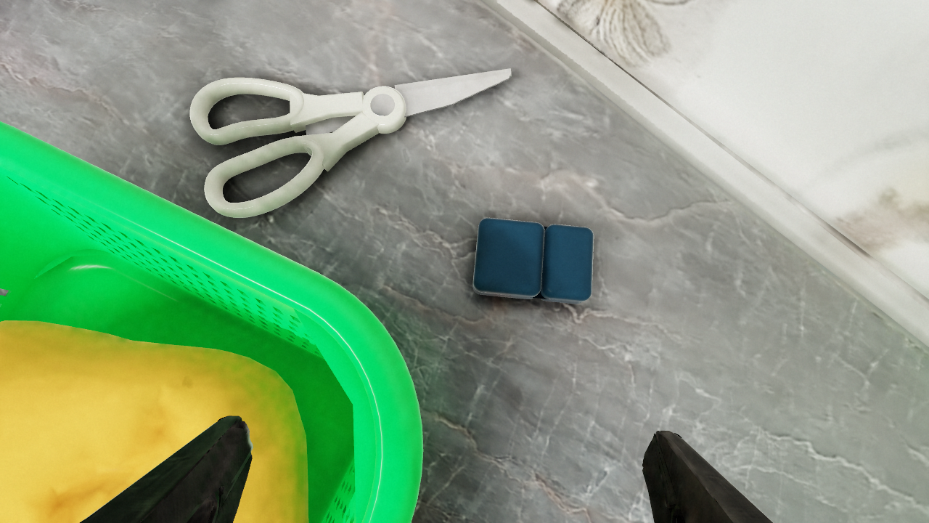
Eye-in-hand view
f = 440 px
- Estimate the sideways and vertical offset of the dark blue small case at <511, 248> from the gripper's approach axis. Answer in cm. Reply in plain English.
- Aligning the claw with the dark blue small case at <511, 248> in the gripper's own frame takes 2.7 cm right and 2.6 cm down.
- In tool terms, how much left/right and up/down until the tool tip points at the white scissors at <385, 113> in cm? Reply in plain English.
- 4.6 cm left and 3.0 cm up to line up with the white scissors at <385, 113>.
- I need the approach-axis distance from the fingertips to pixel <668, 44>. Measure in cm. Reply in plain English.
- Still 24.6 cm.
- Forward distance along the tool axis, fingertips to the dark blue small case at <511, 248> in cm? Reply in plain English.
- 14.2 cm forward.
